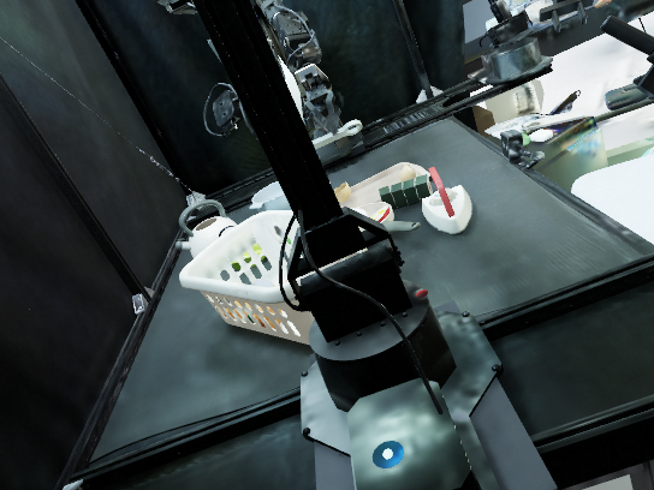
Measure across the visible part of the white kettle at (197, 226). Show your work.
Physical size ≈ 12.8 cm
Opposite edges: (175, 243), (223, 208)
Size in the image = √((223 − 175)² + (243 − 208)²) = 59 px
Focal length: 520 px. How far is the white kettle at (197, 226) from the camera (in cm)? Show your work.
Distance from the camera = focal length × physical size / size in the image = 520 × 12.8 / 59 = 112.8 cm
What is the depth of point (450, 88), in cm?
145.6
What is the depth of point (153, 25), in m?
1.354
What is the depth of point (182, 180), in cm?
152.6
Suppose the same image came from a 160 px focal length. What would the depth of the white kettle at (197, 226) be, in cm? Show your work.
Distance from the camera = focal length × physical size / size in the image = 160 × 12.8 / 59 = 34.7 cm
